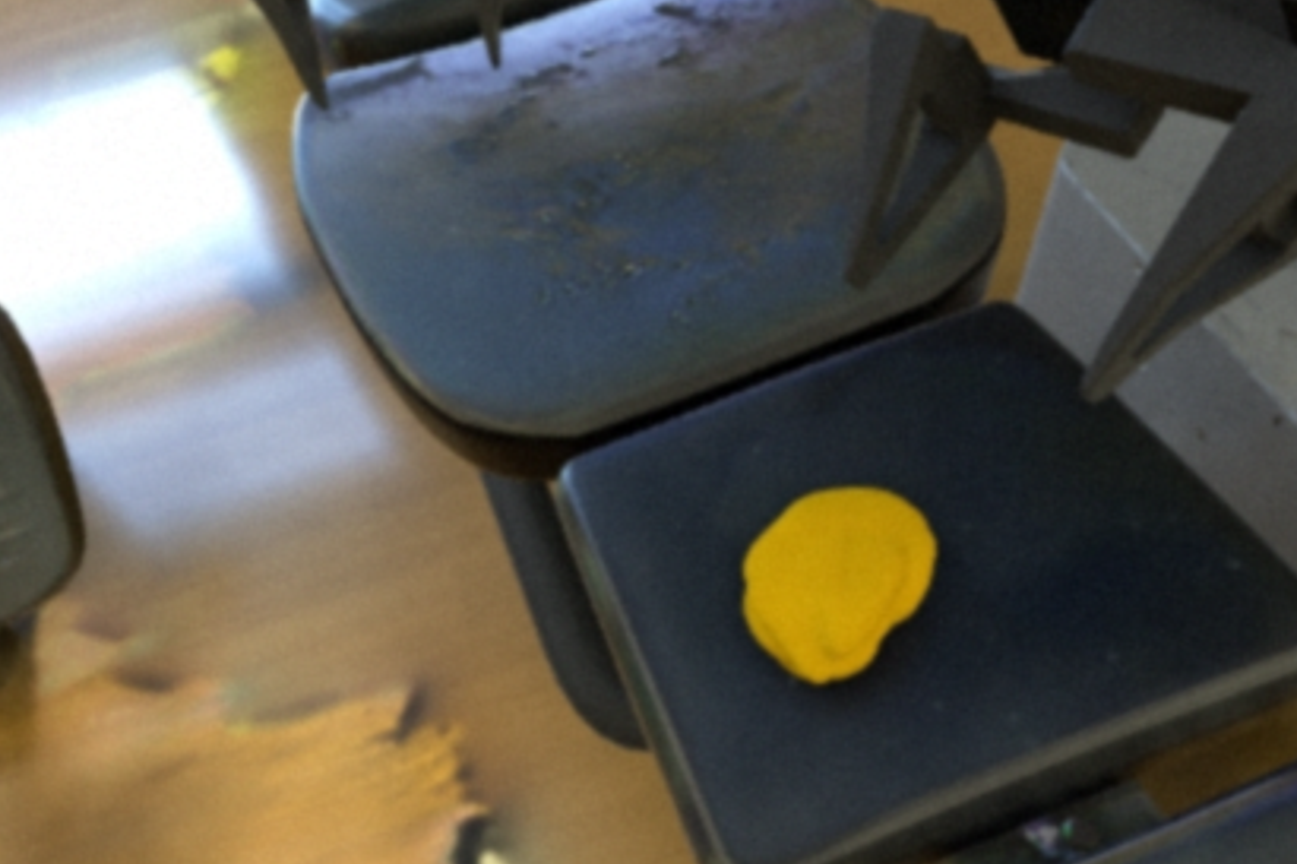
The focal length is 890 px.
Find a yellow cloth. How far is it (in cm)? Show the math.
Pixel: (808, 568)
Endpoints: (768, 651), (901, 499)
Apparent size = √((901 - 768)² + (651 - 499)²) = 202 px
True size ≈ 7.7 cm
Depth = focal length · true size / apparent size = 890 · 7.7 / 202 = 33.9 cm
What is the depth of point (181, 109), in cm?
150.3
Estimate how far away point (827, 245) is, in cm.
45.7
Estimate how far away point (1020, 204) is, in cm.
110.7
